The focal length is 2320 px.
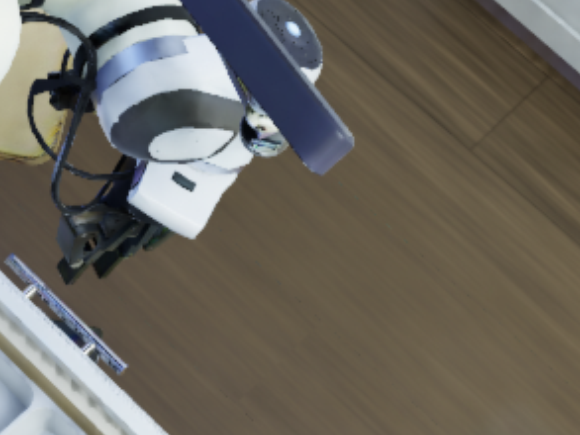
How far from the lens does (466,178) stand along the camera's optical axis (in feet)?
9.88

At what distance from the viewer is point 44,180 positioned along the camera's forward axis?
9.776 feet

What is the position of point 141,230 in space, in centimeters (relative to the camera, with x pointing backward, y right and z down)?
(-198.4, -12.7, 1.1)

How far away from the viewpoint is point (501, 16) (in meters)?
3.09

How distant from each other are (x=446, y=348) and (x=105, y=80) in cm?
123.2

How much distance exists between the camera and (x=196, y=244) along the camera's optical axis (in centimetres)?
295.6

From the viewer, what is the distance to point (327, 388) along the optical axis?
9.480ft

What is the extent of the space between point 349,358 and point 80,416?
3.045ft

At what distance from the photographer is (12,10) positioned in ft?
5.29

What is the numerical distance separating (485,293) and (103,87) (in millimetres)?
1263

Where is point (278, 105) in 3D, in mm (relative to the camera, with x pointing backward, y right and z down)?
(-1529, -8, -74)

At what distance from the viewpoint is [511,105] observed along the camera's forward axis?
3055 millimetres

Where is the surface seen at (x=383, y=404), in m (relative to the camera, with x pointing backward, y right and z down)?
(-2.885, 0.115, 0.232)

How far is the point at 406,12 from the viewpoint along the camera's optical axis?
3.10m

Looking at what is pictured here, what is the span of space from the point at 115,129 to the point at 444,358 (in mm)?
1220

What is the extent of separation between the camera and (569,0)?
285.1cm

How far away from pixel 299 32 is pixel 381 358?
115.6cm

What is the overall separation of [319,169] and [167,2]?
0.32 meters
